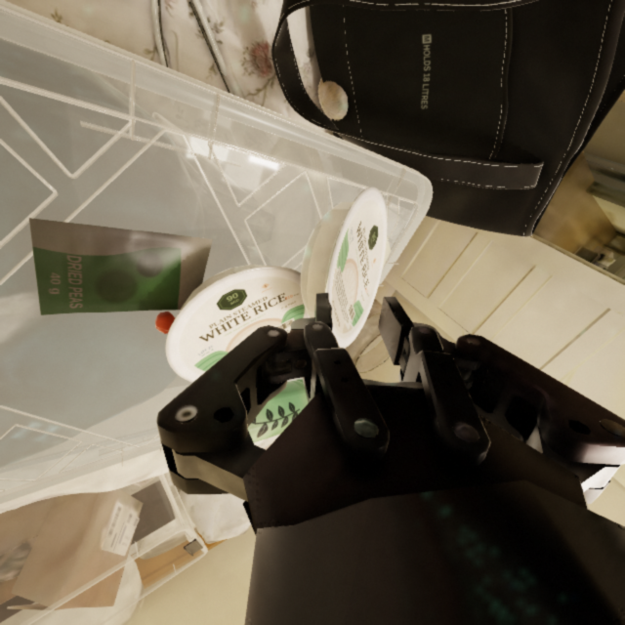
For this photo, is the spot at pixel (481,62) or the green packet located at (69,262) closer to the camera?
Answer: green packet located at (69,262)
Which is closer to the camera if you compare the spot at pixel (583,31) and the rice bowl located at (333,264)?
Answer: rice bowl located at (333,264)
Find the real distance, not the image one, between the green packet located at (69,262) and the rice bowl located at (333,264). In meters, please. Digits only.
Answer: 0.161
